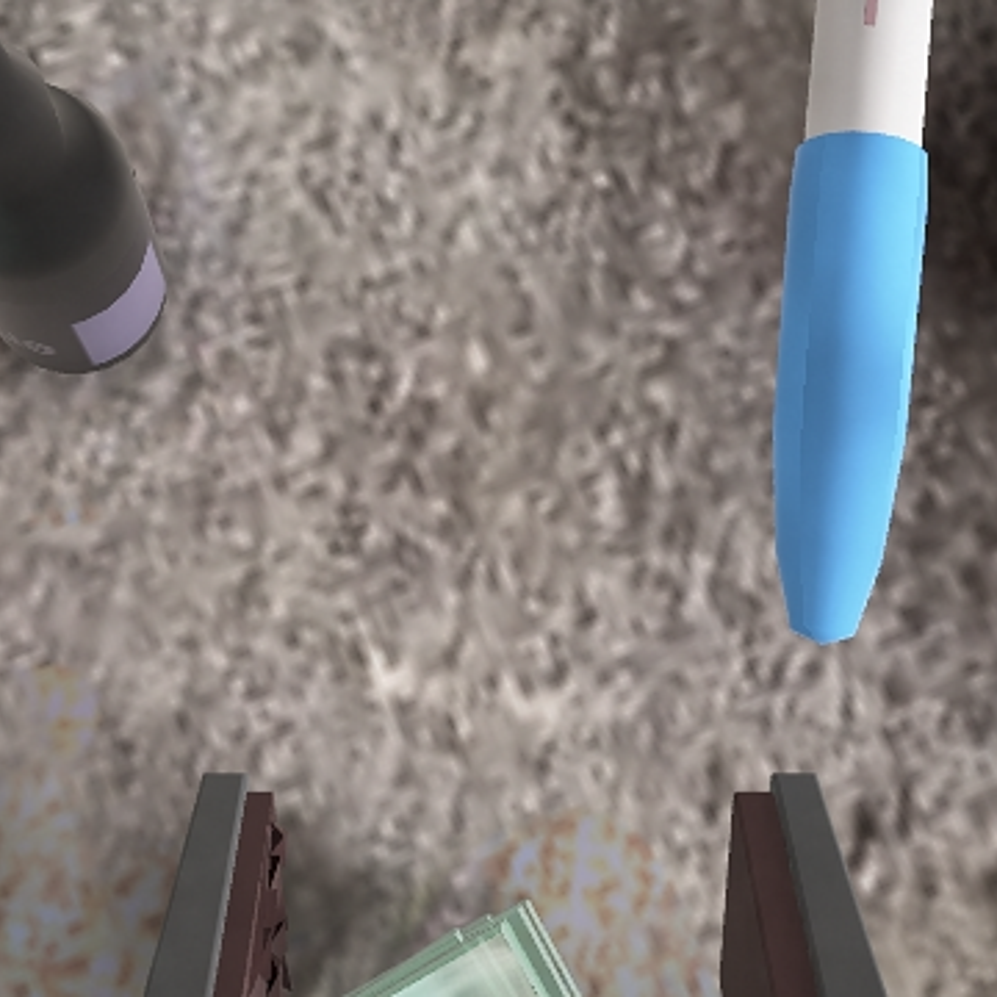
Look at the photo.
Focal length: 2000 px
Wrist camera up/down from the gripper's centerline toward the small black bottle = Up.
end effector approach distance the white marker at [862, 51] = 6.5 cm.
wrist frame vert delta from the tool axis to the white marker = Up 4.8 cm.
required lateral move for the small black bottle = Left.
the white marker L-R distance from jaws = Right 3.4 cm.
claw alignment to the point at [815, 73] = Right 3.1 cm / up 4.5 cm.
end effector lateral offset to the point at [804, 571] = Right 2.8 cm.
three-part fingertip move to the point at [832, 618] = Right 3.0 cm / up 0.4 cm / forward 3.2 cm.
